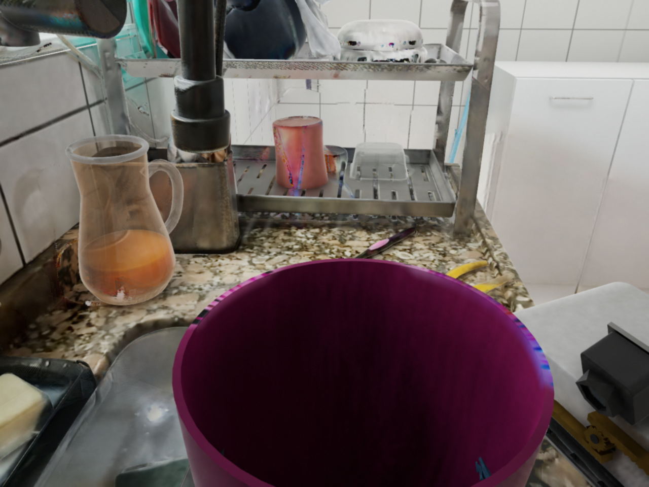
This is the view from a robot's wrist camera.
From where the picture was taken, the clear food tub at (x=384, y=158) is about 85.3 cm away.
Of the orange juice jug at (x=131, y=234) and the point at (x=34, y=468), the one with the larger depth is the orange juice jug at (x=131, y=234).
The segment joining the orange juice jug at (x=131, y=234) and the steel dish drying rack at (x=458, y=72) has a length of 44.6 cm.
